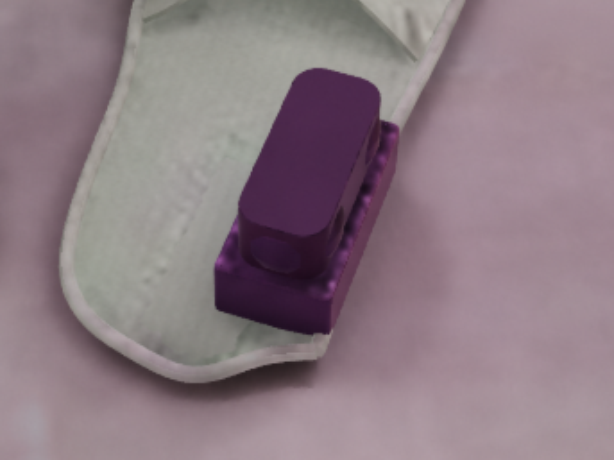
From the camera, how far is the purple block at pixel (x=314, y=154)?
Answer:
~451 mm
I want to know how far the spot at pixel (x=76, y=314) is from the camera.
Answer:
~466 mm
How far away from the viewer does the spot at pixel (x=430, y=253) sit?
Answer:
~488 mm
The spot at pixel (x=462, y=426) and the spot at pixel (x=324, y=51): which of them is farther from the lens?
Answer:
the spot at pixel (x=324, y=51)
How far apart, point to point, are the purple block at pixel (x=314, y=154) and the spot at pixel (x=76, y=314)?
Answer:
~77 mm
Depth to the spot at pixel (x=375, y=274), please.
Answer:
~483 mm
